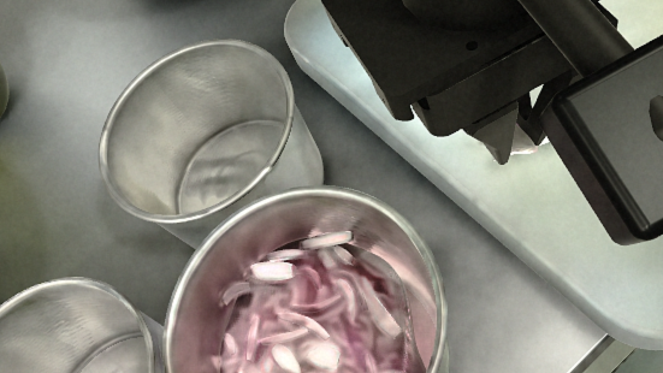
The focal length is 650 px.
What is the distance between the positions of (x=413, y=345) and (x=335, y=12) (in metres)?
0.186

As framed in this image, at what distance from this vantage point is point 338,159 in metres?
0.449

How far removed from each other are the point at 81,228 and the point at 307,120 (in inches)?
7.25

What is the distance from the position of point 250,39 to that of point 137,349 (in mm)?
252

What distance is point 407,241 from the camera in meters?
0.322

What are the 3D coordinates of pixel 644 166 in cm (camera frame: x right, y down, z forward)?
(7.4, -0.5, 15.2)

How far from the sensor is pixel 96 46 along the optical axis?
1.857ft

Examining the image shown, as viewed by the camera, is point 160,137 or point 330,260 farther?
point 160,137

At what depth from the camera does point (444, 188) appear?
40.4 cm

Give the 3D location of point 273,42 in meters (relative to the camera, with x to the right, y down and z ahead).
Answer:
(-0.045, -0.113, 0.514)

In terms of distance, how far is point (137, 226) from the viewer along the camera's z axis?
46.8cm

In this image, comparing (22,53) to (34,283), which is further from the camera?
(22,53)

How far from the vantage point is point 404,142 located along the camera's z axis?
407mm

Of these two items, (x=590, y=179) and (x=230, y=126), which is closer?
(x=590, y=179)

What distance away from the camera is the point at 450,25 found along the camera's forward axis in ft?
0.677

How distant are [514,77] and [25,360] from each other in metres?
0.330

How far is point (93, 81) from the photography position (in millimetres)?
548
